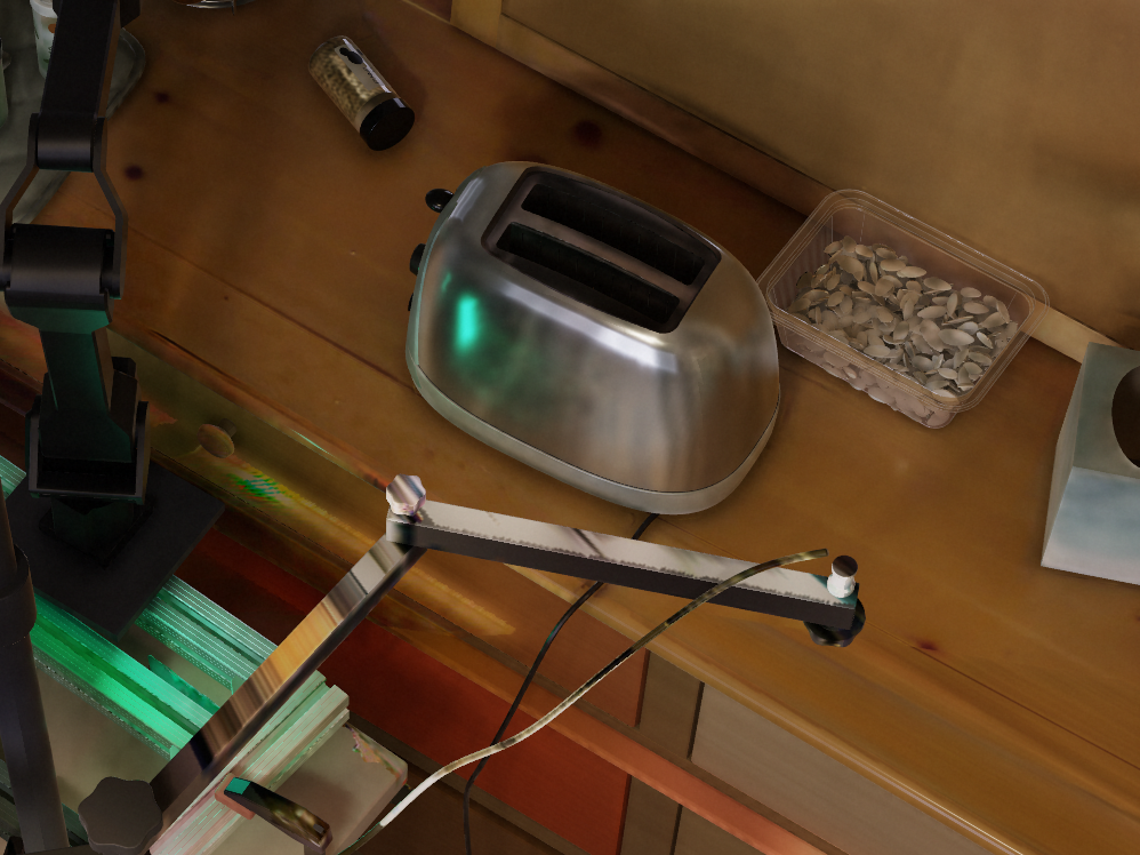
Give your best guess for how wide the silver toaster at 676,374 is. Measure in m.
0.29
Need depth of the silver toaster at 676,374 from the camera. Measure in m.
2.48
